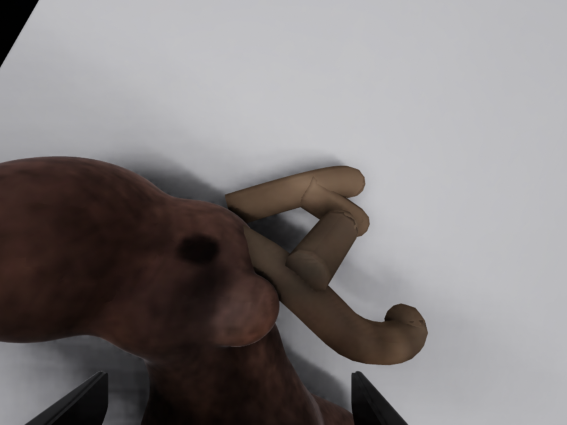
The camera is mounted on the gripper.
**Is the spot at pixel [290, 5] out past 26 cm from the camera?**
No

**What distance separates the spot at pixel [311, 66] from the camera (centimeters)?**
11.6

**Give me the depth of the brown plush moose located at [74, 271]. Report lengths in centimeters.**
4.9

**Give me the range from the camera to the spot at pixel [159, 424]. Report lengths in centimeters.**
8.1

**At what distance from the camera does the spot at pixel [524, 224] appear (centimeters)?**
15.3

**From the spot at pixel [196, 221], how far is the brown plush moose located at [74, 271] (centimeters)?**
2.9

